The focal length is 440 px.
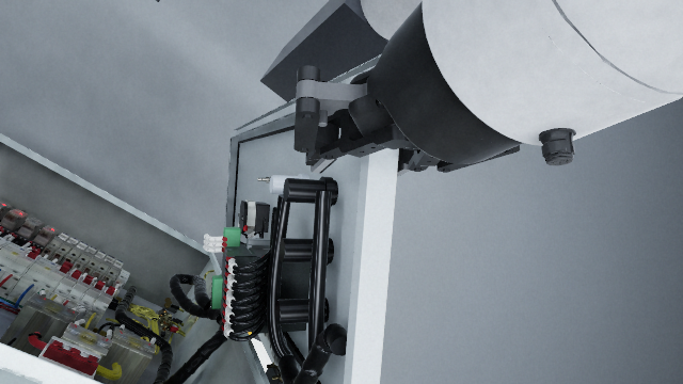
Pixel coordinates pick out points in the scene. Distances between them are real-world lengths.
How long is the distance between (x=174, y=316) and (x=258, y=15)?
4.435 ft

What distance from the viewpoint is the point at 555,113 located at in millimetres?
134

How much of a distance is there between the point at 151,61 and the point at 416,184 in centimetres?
131.6

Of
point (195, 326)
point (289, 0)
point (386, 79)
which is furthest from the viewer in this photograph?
point (289, 0)

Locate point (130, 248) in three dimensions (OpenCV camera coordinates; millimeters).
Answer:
(-471, 125, 975)

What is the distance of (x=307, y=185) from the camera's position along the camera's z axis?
15.41 inches

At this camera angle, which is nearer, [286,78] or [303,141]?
[303,141]

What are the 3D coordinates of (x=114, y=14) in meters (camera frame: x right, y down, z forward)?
(-0.869, -0.681, 1.672)

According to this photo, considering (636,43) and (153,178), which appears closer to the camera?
(636,43)

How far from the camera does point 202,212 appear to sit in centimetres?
183.6

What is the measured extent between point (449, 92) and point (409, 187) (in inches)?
80.57

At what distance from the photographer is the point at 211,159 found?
183.6 centimetres

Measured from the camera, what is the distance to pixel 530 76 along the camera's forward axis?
125 mm

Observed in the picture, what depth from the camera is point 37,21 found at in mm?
1587

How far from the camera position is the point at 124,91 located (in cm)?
170.2

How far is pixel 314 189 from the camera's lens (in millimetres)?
392

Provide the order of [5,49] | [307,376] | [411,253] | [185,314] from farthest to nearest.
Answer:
[411,253]
[5,49]
[185,314]
[307,376]

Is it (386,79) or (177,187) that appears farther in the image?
(177,187)

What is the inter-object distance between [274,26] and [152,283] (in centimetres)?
129.7

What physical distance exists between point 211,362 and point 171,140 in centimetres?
134.7

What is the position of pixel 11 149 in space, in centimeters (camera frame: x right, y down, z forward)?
(-66.9, -8.5, 88.4)

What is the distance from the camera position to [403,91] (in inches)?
7.05

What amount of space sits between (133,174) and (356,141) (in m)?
1.709
